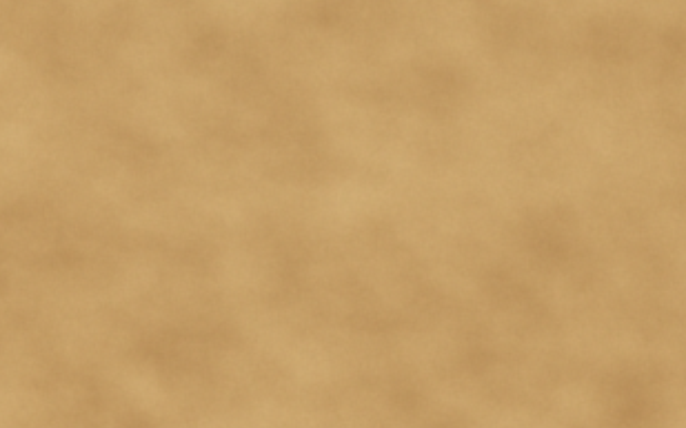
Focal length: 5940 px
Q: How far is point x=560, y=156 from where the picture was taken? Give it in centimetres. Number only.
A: 36.4
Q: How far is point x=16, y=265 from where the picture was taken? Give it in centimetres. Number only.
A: 37.9
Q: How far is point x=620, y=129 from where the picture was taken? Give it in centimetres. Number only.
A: 36.2
